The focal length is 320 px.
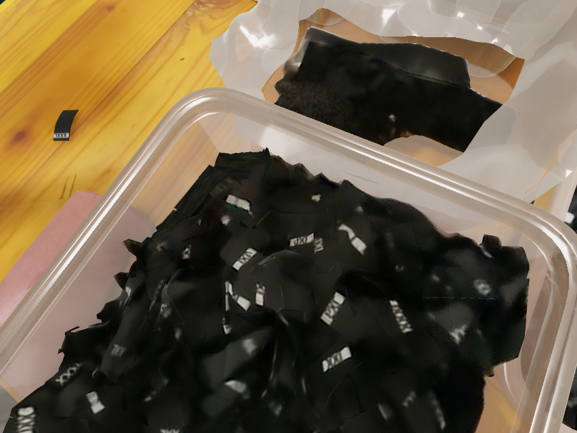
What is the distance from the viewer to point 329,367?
113mm

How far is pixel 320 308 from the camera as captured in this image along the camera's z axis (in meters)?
0.122

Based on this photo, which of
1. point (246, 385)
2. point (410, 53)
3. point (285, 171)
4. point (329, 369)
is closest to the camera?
point (329, 369)

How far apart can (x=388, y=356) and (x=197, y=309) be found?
2.97 inches

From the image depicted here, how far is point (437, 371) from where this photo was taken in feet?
0.382

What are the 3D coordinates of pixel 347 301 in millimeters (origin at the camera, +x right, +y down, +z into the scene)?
(22, 31, 118)

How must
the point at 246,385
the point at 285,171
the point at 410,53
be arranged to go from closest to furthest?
the point at 246,385, the point at 285,171, the point at 410,53

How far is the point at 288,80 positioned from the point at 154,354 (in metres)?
0.165

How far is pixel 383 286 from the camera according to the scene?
0.431 feet

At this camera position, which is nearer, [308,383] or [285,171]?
[308,383]

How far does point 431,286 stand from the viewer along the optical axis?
126 millimetres

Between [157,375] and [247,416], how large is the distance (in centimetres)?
4.0

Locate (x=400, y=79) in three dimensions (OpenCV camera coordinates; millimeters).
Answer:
(66, -81, 191)

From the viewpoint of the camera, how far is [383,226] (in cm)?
14.0

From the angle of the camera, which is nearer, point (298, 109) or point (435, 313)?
point (435, 313)

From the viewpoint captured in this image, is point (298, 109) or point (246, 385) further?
point (298, 109)

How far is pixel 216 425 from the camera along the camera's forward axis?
0.131 meters

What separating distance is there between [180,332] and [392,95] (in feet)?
0.564

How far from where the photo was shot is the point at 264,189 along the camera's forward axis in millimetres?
156

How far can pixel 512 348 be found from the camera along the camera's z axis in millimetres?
108

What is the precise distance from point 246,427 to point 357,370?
0.191 ft

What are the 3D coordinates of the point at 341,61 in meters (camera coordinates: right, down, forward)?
(0.031, -0.092, 0.191)

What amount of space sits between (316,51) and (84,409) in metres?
0.215
